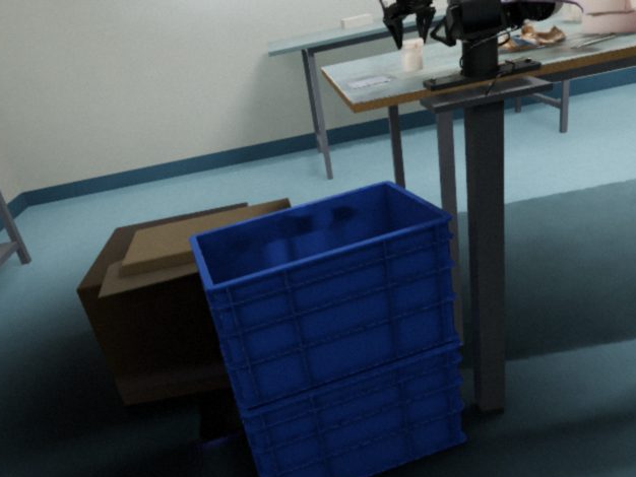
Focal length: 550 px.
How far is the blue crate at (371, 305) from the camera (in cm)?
107.8
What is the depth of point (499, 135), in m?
1.04
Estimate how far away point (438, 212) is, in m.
1.08
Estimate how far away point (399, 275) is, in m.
1.08
